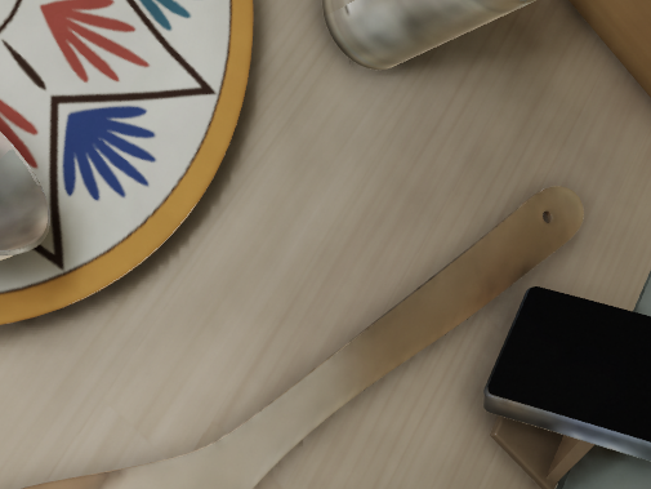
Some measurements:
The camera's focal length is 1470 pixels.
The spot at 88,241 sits 48.3 centimetres from the camera.
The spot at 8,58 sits 48.9 centimetres from the camera.
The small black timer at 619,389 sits 58.2 centimetres from the camera.
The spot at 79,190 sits 49.1 centimetres from the camera.
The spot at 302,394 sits 54.0 centimetres from the camera.
